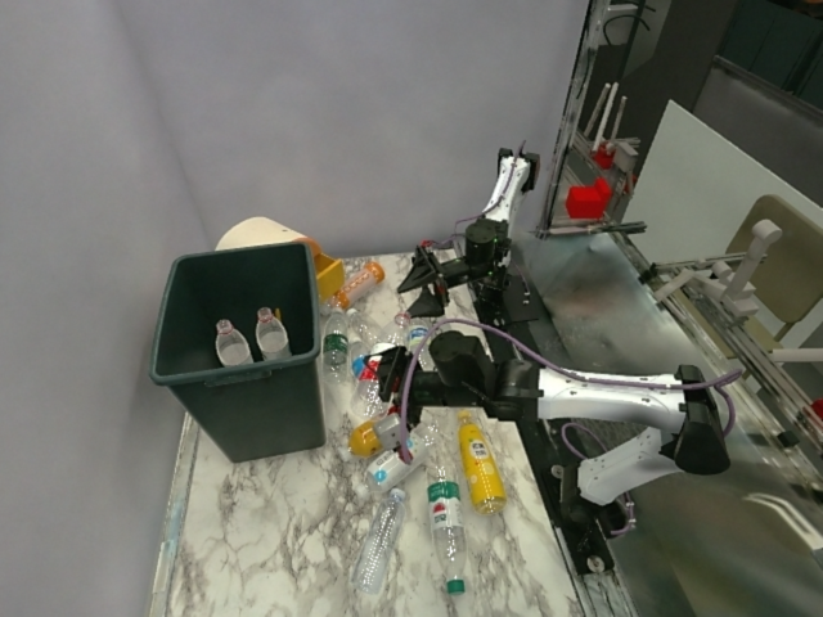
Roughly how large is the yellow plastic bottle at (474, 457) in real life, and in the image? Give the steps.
Physical span: about 21.2 cm
Edges: (460, 415), (493, 513)
Apparent span = sqrt((493 - 460)^2 + (513 - 415)^2) = 103 px
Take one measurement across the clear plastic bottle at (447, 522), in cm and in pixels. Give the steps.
Physical span: about 6.2 cm
Edges: (430, 525), (464, 521)
Apparent span = sqrt((464 - 430)^2 + (525 - 521)^2) = 34 px
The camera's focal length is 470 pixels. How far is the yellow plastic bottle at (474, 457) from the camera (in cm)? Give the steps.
Distance from the camera = focal length * physical span / apparent span = 470 * 21.2 / 103 = 96.7 cm
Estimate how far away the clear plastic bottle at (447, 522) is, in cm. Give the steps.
Distance from the camera = focal length * physical span / apparent span = 470 * 6.2 / 34 = 85.7 cm
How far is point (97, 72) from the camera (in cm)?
84.0
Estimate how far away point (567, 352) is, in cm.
120.5
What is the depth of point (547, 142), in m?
1.364
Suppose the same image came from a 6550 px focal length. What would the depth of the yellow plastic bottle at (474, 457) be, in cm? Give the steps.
Distance from the camera = focal length * physical span / apparent span = 6550 * 21.2 / 103 = 1348.2 cm
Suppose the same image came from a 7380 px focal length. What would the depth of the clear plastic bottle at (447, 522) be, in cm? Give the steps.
Distance from the camera = focal length * physical span / apparent span = 7380 * 6.2 / 34 = 1345.8 cm
